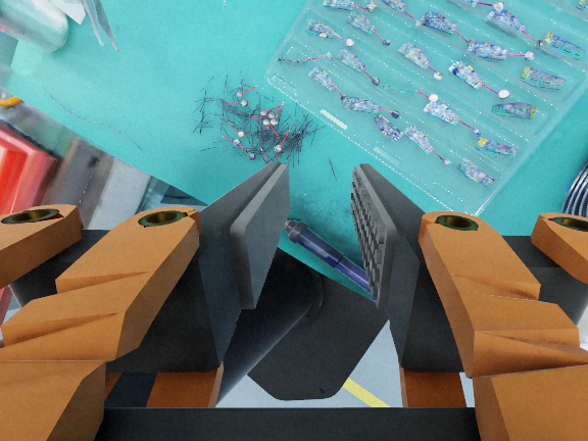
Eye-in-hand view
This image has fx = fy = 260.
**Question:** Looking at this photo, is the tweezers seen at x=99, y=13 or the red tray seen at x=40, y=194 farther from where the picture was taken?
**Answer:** the red tray

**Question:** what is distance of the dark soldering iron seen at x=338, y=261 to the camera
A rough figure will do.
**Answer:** 22 centimeters

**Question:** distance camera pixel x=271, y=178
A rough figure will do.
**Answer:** 9 centimeters

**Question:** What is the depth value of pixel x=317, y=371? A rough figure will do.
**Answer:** 60 centimeters

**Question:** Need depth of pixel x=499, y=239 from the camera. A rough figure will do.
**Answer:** 3 centimeters

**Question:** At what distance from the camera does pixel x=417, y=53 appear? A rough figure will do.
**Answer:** 20 centimeters

